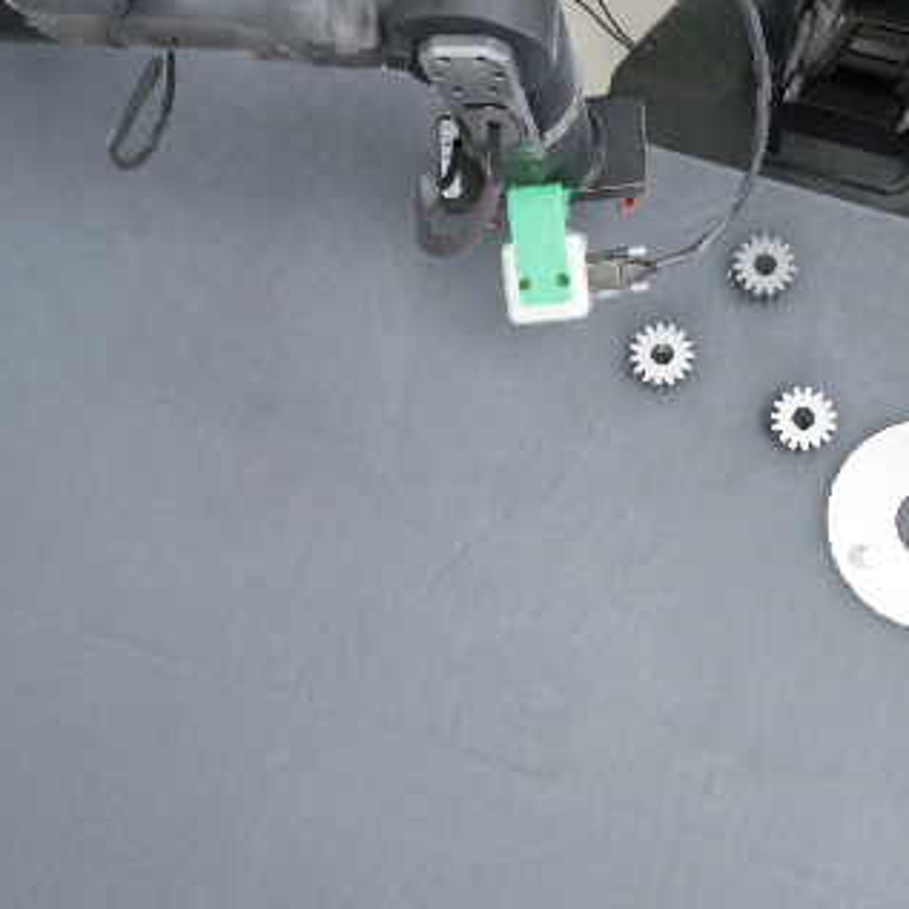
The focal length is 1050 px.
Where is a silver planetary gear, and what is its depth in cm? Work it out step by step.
Pixel: (772, 259)
Edges: (731, 262), (793, 278)
Apparent size = sqrt((793 - 731)^2 + (278 - 262)^2) = 64 px
Physical size: about 4.2 cm
Distance from the camera = focal length * physical size / apparent size = 1050 * 4.2 / 64 = 68.9 cm
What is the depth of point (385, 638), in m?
0.70
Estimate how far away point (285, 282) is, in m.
0.74
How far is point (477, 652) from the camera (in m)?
0.70
